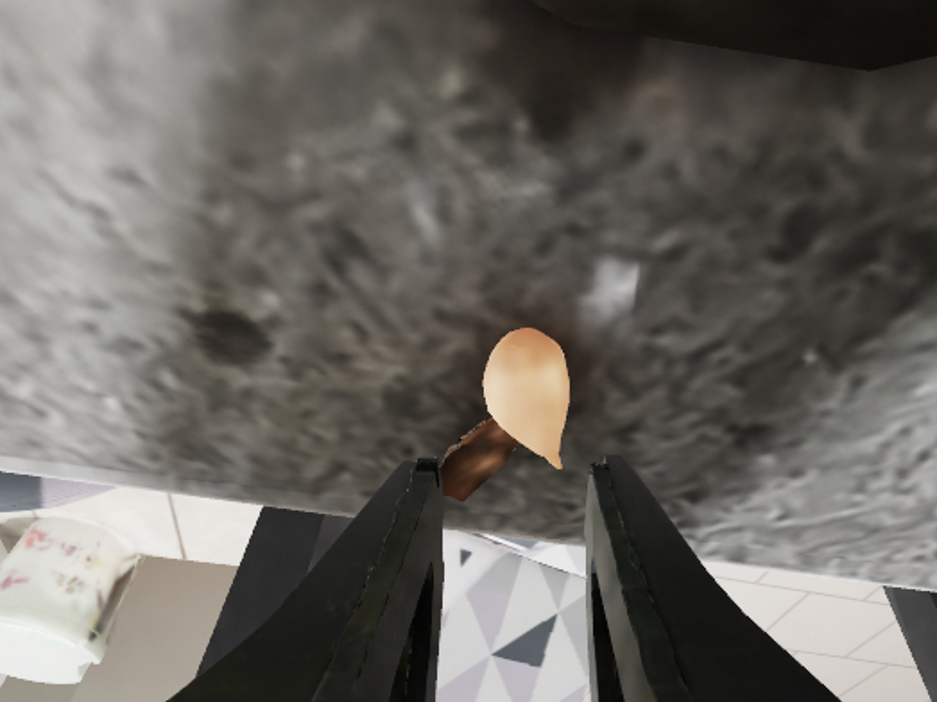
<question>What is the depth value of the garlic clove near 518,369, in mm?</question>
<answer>98 mm or so.</answer>
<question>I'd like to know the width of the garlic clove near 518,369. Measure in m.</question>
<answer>0.014 m or so.</answer>
